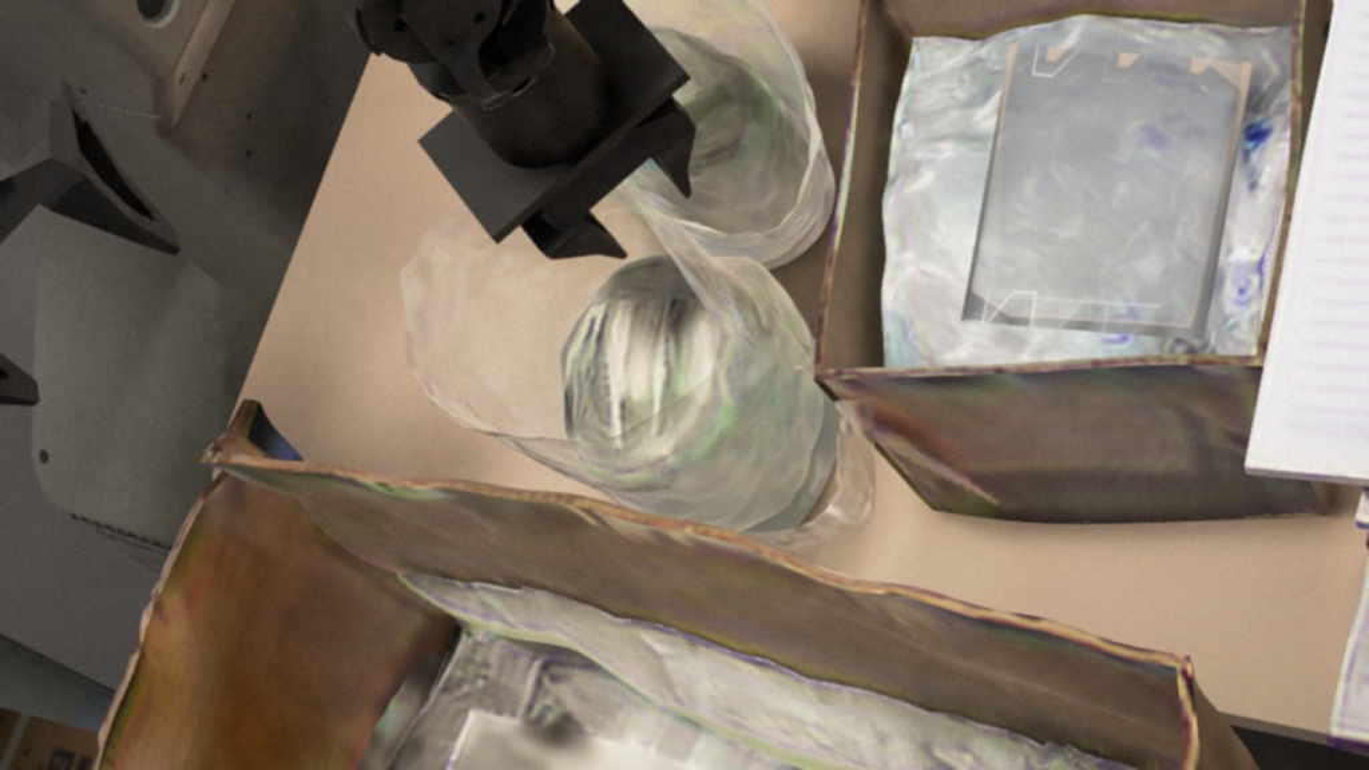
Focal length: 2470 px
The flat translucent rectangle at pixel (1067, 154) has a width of 3.9in.
